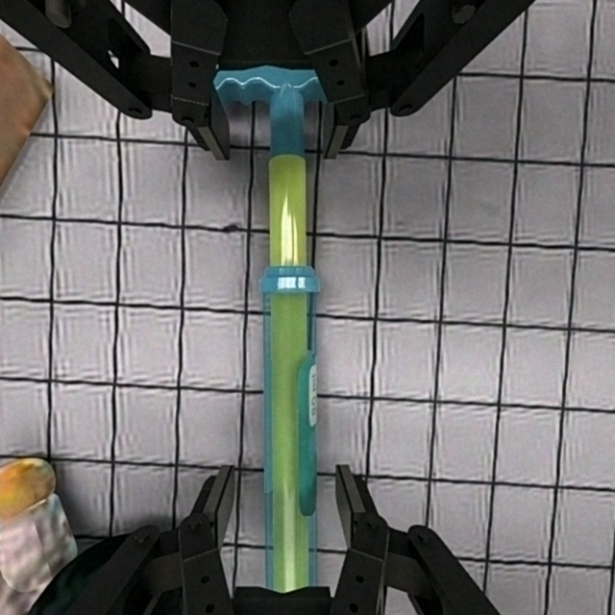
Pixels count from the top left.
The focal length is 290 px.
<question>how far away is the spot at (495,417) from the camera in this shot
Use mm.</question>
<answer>187 mm</answer>
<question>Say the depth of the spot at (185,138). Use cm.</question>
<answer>16.2 cm</answer>
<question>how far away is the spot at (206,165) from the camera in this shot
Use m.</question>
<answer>0.164 m</answer>
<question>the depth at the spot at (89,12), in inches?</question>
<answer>3.1 in</answer>
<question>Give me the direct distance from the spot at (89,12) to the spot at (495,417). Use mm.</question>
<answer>258 mm</answer>
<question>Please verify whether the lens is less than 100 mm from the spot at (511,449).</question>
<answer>no</answer>
